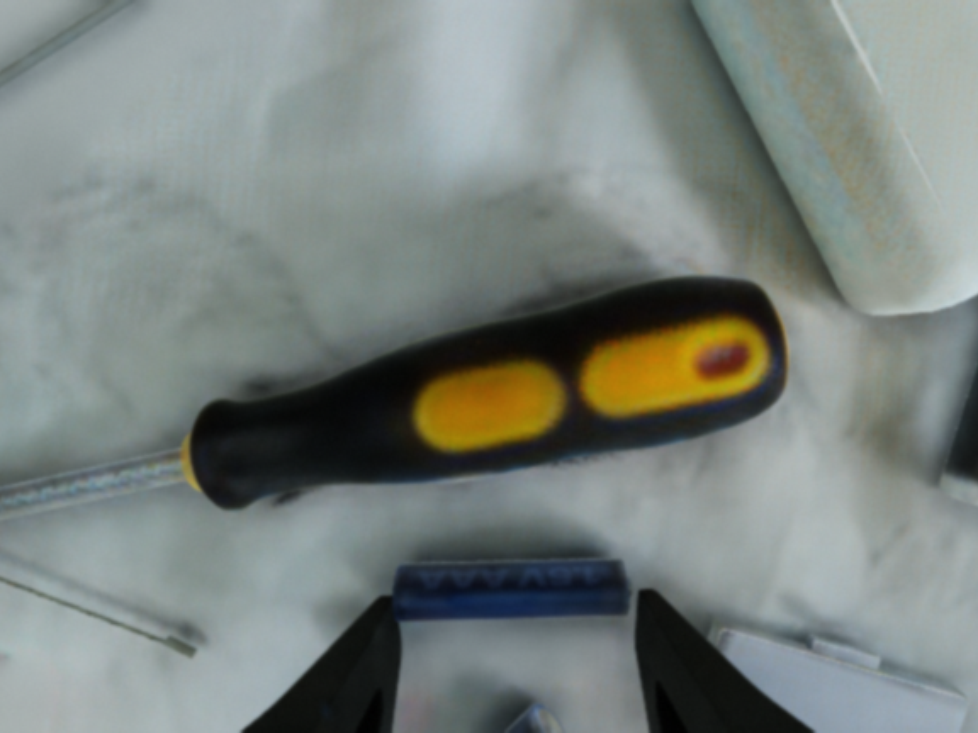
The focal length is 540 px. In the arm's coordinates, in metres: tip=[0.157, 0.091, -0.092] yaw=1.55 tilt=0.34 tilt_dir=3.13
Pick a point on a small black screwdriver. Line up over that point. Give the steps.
Small black screwdriver: pixel (41, 53)
Where the gripper would land: (517, 606)
Error right in the image ≈ -0.086 m
Error up in the image ≈ 0.108 m
Image right, in the arm's axes = (cos(yaw), sin(yaw)) = (cos(1.55), sin(1.55)) = (0.021, 1.000)
Image up, in the arm's axes = (-sin(yaw), cos(yaw)) = (-1.000, 0.021)
Move = error right × image right + error up × image up = -0.086 × (0.021, 1.000) + 0.108 × (-1.000, 0.021) = (-0.110, -0.084) m
New position = tip + move = (0.157, 0.091) + (-0.110, -0.084) = (0.047, 0.007) m
Distance to move = √((-0.110)² + (-0.084)²) = 0.138 m
Lined up before the move (within 0.02 m)? 0.138 ≥ 0.02, so no
